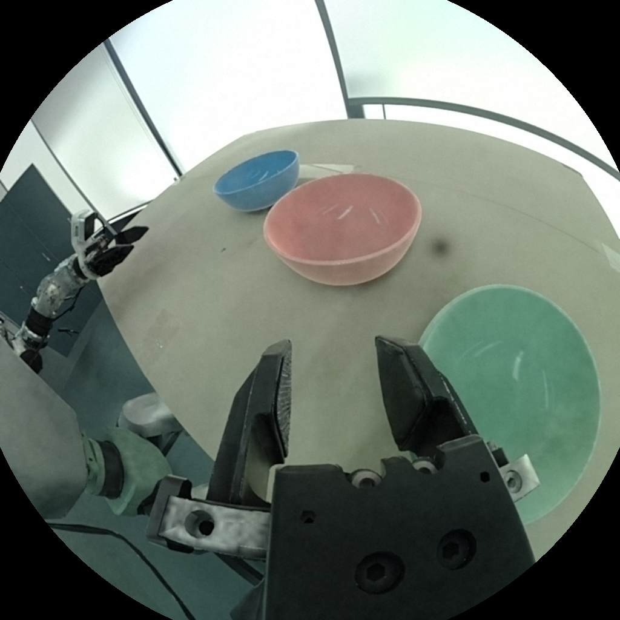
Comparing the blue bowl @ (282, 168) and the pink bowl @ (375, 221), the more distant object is the blue bowl.
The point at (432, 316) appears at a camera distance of 168 mm.
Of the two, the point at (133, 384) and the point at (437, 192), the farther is the point at (133, 384).
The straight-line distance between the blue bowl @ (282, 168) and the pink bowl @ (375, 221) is 210 mm.
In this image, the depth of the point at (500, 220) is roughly 201 mm.
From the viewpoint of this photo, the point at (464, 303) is 113 mm away.
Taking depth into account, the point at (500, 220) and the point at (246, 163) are 385 mm apart.
